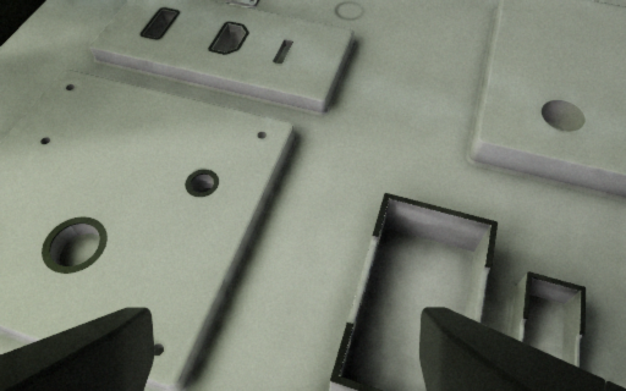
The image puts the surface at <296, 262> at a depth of 7.0 inches.
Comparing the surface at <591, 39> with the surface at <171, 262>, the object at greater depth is the surface at <591, 39>.
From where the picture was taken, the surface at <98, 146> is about 7.7 inches away.
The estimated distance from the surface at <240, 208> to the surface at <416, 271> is 2.7 inches.
